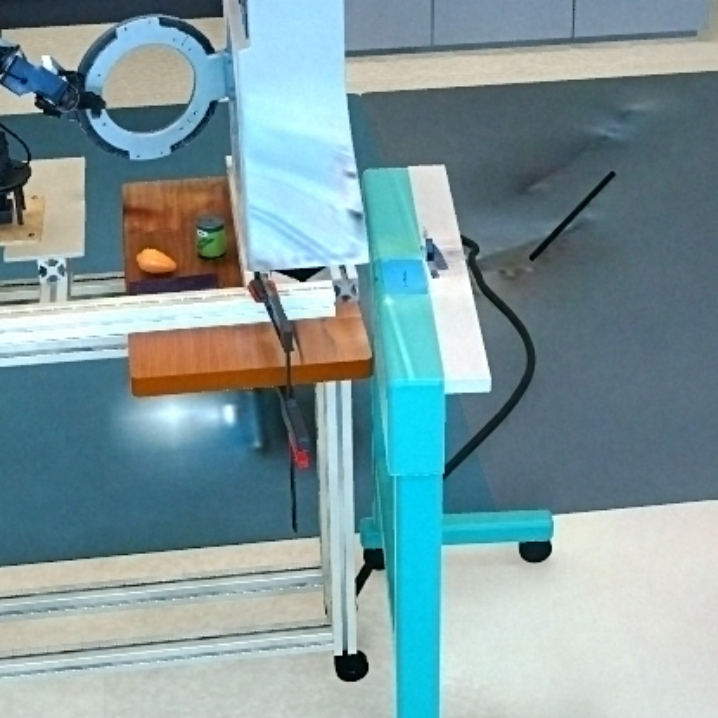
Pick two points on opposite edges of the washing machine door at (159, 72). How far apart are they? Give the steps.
Actual span ~ 23.1 cm
Endpoints: (94, 143), (199, 31)
Span in pixels = sqrt((199 - 94)**2 + (143 - 31)**2) = 154 px
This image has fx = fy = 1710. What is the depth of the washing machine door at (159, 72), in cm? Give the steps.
Distance = focal length * actual span / span in pixels = 1710 * 23.1 / 154 = 256.5 cm
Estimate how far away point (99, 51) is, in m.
2.499
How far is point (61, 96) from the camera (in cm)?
234.2
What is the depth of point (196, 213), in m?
2.670
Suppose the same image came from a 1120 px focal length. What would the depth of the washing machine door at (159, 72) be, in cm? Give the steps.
Distance = focal length * actual span / span in pixels = 1120 * 23.1 / 154 = 168.0 cm
